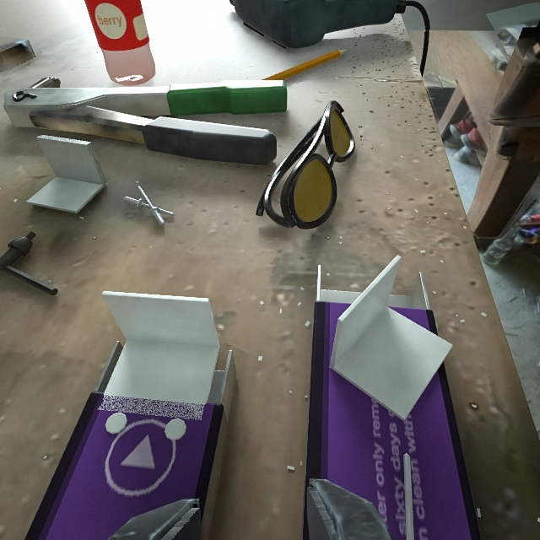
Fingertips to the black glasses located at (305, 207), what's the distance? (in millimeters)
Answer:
191mm
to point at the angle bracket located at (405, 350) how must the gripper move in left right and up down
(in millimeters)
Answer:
Right by 60mm; up by 13mm
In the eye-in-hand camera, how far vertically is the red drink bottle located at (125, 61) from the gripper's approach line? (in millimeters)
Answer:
Up by 259mm
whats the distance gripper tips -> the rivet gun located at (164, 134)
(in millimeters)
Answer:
284mm
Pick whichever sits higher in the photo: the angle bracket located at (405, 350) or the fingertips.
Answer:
The angle bracket located at (405, 350)
